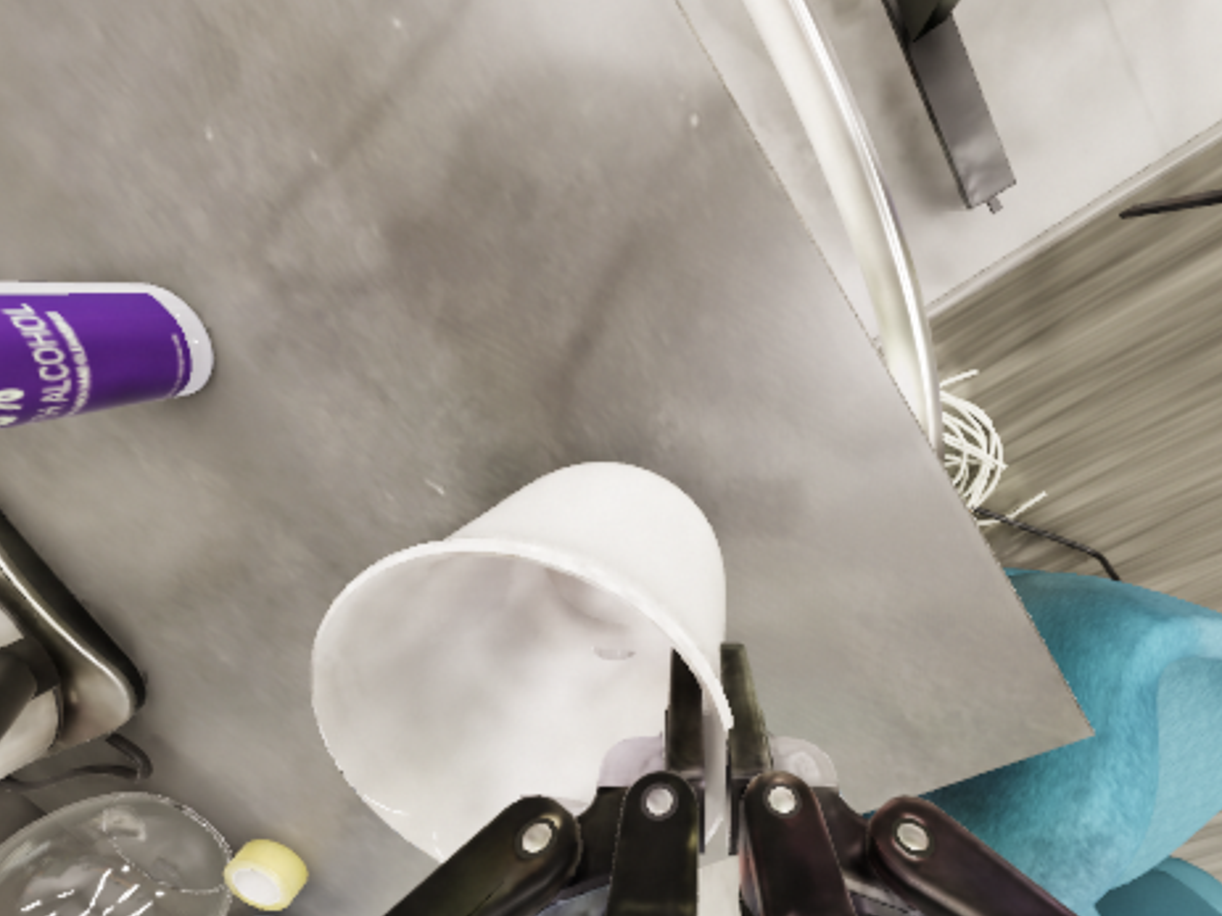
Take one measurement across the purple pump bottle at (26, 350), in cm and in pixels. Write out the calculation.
Real size ≈ 4.8 cm
Endpoints: (26, 282), (26, 424)
Size in the image = 424 - 282 = 142 px
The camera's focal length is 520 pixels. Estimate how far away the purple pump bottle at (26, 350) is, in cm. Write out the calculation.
Distance = focal length * real size / size in the image = 520 * 4.8 / 142 = 17.6 cm
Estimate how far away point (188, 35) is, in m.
0.184
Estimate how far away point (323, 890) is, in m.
0.347
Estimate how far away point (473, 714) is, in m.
0.148
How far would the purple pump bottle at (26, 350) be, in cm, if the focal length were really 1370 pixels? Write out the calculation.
Distance = focal length * real size / size in the image = 1370 * 4.8 / 142 = 46.3 cm
